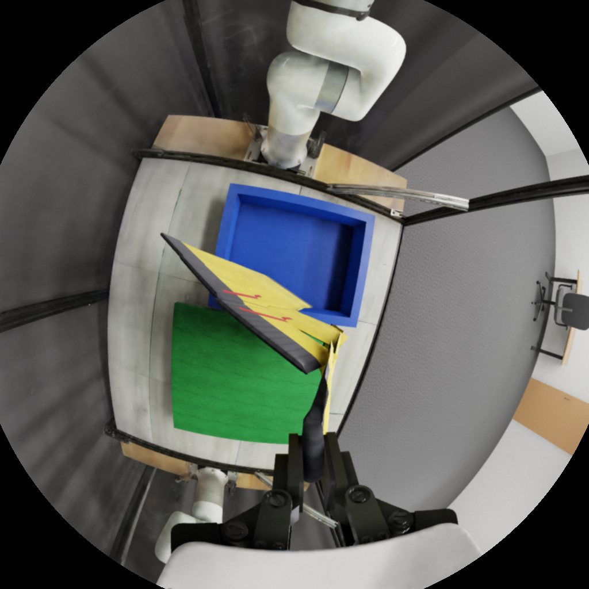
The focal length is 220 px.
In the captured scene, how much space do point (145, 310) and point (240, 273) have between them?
0.377 meters

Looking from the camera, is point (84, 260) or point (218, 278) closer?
point (218, 278)

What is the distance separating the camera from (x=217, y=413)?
0.489 meters

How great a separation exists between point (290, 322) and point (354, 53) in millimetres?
332

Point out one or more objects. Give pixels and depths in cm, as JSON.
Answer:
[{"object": "shorts", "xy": [276, 320], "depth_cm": 19.3}]

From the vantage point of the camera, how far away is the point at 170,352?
524mm

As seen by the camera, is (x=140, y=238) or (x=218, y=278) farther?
(x=140, y=238)

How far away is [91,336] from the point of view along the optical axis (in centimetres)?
50.3

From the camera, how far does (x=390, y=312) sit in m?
1.500

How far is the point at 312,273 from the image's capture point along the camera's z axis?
1.819 feet

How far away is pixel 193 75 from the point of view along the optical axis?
43.8cm

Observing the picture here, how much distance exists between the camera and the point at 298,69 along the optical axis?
0.643 ft

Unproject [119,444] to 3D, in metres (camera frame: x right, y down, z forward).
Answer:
(-0.730, 0.629, 0.566)

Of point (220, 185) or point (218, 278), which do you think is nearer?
point (218, 278)

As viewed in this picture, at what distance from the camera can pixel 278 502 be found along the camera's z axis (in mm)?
61

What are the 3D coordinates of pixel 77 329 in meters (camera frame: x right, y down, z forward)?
(-0.650, 0.104, 0.430)

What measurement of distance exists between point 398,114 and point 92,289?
1.353 metres

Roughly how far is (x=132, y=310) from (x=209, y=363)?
0.897 ft
